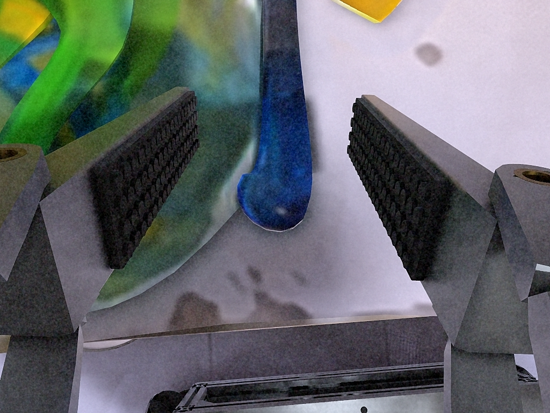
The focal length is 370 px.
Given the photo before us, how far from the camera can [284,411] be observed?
0.53 metres

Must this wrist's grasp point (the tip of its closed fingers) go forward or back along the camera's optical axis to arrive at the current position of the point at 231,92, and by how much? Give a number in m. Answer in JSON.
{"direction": "forward", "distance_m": 0.067}

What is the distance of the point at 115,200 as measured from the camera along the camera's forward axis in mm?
65

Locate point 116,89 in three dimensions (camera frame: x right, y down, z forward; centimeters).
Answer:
(-8.2, -6.1, 19.5)

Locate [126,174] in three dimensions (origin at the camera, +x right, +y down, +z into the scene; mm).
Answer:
(-27, -6, 67)

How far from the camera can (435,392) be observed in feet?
1.78

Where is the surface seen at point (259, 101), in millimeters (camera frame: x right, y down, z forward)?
(-8, -56, 198)

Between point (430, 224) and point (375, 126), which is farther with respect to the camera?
point (375, 126)

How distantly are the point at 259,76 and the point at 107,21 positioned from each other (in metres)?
0.08

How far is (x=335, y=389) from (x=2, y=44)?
2.207 ft

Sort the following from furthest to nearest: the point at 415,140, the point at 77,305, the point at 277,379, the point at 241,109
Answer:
1. the point at 277,379
2. the point at 241,109
3. the point at 415,140
4. the point at 77,305

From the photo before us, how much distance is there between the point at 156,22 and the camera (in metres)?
0.20

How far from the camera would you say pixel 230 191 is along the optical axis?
18.2 cm

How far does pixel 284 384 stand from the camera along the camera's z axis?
0.67 metres

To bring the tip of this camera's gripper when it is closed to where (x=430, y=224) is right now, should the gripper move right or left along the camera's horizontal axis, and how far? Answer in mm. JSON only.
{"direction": "right", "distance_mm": 27}

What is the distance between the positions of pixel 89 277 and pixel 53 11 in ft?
0.59

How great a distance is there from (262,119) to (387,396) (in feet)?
1.65

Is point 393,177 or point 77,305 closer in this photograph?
point 77,305

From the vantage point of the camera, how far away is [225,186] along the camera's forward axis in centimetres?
18.3

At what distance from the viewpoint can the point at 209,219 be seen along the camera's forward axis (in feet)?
0.58

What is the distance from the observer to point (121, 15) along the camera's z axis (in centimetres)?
18.4

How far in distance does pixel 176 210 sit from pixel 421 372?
65.5cm

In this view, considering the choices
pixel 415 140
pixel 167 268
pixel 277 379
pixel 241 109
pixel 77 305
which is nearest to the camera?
pixel 77 305

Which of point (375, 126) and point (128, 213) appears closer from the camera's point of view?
point (128, 213)

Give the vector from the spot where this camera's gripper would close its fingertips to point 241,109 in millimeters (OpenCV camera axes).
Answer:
(-17, -21, 65)

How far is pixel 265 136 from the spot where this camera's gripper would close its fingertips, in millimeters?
54
